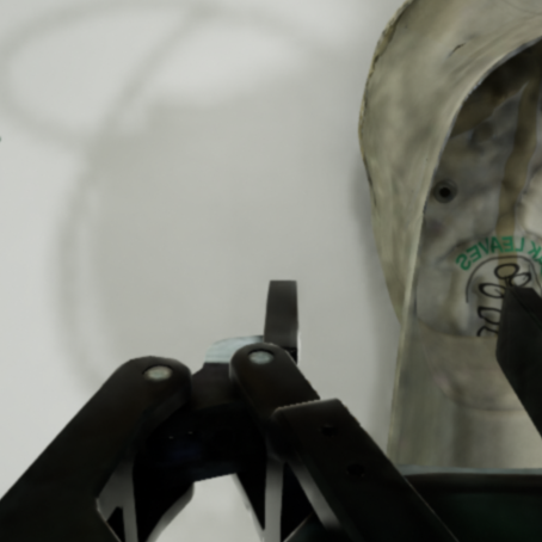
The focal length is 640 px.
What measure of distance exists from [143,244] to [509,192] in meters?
0.142

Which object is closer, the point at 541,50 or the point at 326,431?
the point at 326,431

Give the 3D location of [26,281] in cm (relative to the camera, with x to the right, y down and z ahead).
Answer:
(-9.1, 0.4, 24.5)

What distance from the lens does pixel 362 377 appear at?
0.804 feet

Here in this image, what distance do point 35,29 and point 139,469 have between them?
0.666ft

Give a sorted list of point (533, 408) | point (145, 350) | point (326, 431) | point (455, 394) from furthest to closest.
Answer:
point (145, 350) > point (455, 394) > point (533, 408) > point (326, 431)

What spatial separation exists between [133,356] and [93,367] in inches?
0.57

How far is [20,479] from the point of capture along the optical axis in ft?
0.302

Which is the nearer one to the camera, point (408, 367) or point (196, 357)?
point (408, 367)

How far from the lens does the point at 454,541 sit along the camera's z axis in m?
0.075

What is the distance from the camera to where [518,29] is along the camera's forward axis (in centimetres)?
17.4

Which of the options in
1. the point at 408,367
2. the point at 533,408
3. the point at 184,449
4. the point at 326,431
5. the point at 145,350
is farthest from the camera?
the point at 145,350

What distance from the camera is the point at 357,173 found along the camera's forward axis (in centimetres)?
25.5

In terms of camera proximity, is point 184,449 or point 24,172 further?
point 24,172

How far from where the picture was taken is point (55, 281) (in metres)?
0.246

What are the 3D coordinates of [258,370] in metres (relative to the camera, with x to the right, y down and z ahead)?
(-0.002, 0.018, 0.117)

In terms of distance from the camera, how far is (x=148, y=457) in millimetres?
121

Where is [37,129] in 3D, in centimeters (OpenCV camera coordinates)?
(-9.0, -5.5, 25.3)

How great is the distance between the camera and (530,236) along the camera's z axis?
246mm

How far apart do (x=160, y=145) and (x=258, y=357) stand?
15.3 centimetres

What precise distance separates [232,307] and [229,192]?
0.147 feet

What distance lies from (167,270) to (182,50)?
90 mm

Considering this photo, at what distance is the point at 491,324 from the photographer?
0.244m
